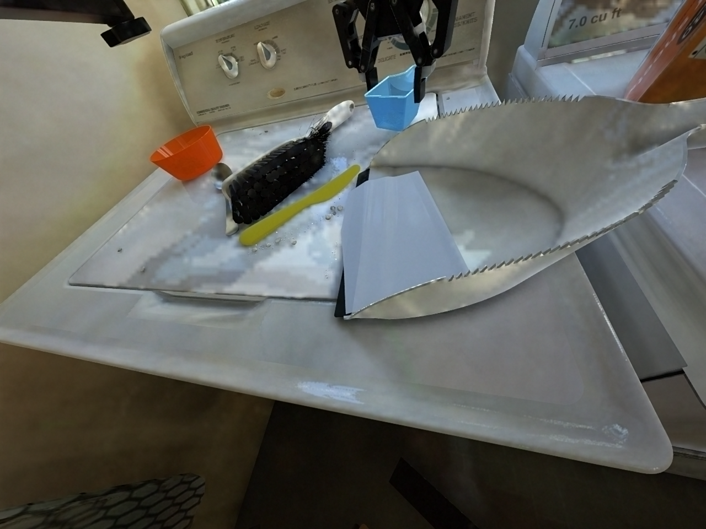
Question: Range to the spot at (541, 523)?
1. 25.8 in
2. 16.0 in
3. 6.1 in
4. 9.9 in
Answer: 1

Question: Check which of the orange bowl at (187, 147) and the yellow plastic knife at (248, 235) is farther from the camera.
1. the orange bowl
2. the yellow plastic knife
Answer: 1

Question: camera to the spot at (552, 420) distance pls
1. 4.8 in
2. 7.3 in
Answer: 1

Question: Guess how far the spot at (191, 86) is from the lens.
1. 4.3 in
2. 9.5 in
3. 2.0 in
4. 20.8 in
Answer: 4

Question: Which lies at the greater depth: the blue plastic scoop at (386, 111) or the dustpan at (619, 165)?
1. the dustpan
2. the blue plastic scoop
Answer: 2

